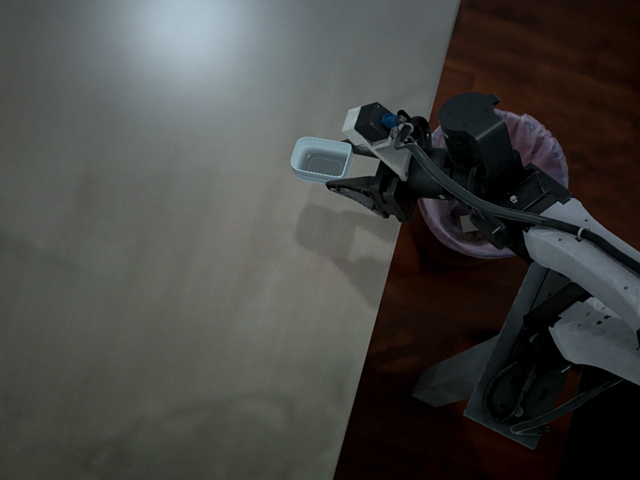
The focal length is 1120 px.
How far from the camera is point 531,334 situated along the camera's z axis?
124.1 centimetres

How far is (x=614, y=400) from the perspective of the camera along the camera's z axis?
1.666 metres

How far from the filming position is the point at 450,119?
44.50 inches

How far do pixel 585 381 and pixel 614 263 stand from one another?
0.690 meters

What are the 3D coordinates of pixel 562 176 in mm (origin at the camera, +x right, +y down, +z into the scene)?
(416, -109, 1921)

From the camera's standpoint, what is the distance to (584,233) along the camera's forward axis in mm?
1058

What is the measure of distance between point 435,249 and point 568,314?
2.779 ft

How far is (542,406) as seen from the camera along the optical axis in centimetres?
134.6

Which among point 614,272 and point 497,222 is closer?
point 614,272

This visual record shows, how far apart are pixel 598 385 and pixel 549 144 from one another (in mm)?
807

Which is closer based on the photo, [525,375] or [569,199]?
[569,199]

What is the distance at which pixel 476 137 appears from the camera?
110.3 cm

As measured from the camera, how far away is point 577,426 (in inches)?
65.48

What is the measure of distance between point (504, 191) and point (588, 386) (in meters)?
0.615

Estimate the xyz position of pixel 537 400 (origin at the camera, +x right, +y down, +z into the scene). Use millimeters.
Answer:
(262, 193, 1347)

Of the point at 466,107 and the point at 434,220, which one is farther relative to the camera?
the point at 434,220

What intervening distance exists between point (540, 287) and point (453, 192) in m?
0.338

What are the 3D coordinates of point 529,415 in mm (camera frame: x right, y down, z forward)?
(251, 211, 1343)

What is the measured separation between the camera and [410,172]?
120.9cm

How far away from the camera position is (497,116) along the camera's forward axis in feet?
3.650

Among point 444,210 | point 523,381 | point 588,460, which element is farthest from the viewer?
point 444,210

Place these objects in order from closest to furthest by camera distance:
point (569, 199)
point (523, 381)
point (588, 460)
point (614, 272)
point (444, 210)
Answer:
1. point (614, 272)
2. point (569, 199)
3. point (523, 381)
4. point (588, 460)
5. point (444, 210)

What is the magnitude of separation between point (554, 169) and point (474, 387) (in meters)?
0.463
